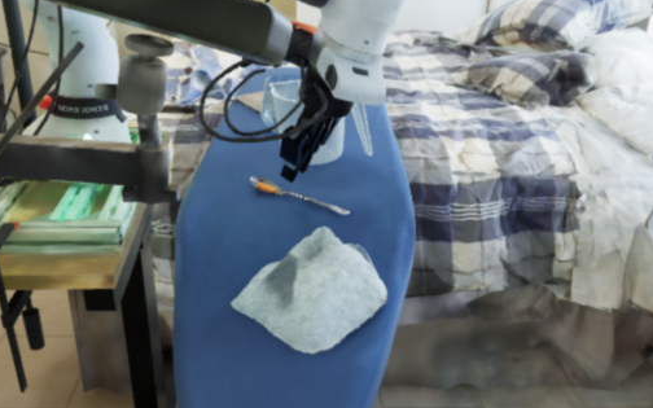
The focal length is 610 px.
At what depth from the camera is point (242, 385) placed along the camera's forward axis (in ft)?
1.830

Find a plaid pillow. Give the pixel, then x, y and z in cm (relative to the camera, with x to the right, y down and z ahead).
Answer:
(535, 86), at (67.2, -37.9, 197.5)

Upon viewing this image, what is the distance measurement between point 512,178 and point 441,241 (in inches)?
9.77

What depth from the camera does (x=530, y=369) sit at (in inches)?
72.42

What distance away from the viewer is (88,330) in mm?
1725

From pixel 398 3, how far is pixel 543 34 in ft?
6.121

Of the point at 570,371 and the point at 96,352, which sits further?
the point at 570,371

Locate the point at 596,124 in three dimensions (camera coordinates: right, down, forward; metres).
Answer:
(0.825, -0.241, 1.880)

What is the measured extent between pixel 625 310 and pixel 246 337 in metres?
1.510

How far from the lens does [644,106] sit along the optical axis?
1.726 metres

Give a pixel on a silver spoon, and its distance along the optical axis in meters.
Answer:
(280, 191), 0.929 meters

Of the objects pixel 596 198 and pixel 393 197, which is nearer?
pixel 393 197

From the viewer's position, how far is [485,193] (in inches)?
62.32

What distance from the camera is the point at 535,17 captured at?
240.1 centimetres

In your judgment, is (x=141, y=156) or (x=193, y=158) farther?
(x=193, y=158)

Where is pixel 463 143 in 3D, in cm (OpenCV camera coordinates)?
(37.6, -16.8, 169.2)

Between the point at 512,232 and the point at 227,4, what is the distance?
4.635ft

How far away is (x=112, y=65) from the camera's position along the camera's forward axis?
104.7 cm

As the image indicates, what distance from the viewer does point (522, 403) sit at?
1.813m
